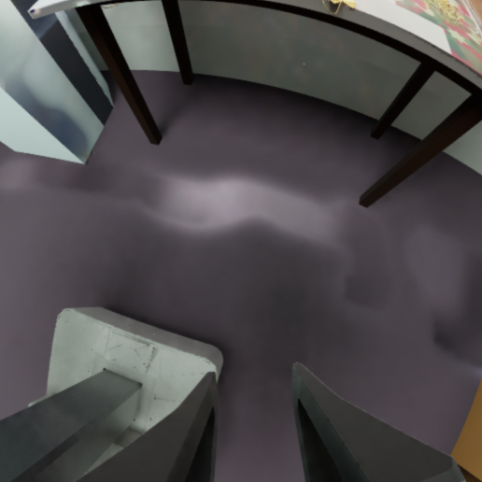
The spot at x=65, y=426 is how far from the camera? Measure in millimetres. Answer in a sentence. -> The depth is 346 mm.
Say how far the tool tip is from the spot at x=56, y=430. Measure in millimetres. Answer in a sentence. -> The fingertips are 426 mm from the spot at x=56, y=430.
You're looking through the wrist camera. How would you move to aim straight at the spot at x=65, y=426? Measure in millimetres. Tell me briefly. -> Approximately 300 mm to the left and 283 mm down.
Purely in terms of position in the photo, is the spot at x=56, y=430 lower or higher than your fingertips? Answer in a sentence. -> The spot at x=56, y=430 is lower in the photo.
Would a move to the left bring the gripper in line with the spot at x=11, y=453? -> yes
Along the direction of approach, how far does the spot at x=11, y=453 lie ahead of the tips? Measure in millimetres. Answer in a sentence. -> That'd be 31 mm.
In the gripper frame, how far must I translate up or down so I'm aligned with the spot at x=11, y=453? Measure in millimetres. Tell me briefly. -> 221 mm down relative to the gripper axis.
